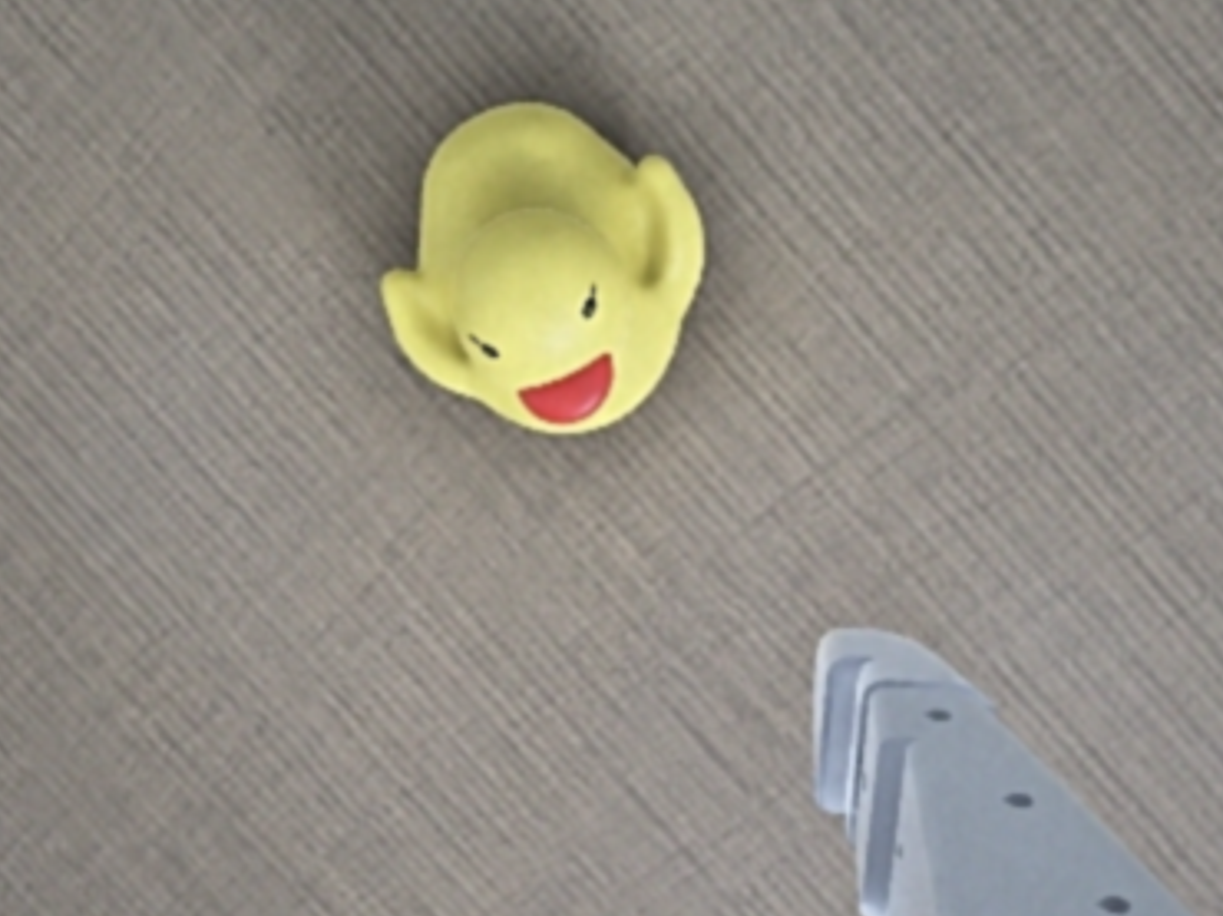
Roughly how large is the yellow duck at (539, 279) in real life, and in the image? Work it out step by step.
Actual size: about 2.9 cm
Edge pixels: (482, 399), (606, 142)
Size in pixels = sqrt((606 - 482)^2 + (399 - 142)^2) = 285 px
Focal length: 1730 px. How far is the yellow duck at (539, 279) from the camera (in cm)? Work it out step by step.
Depth = focal length * actual size / size in pixels = 1730 * 2.9 / 285 = 17.6 cm
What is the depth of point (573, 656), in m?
0.200
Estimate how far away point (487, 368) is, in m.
0.171
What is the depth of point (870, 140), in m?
0.184
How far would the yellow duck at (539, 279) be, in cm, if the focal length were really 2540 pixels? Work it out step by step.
Depth = focal length * actual size / size in pixels = 2540 * 2.9 / 285 = 25.8 cm
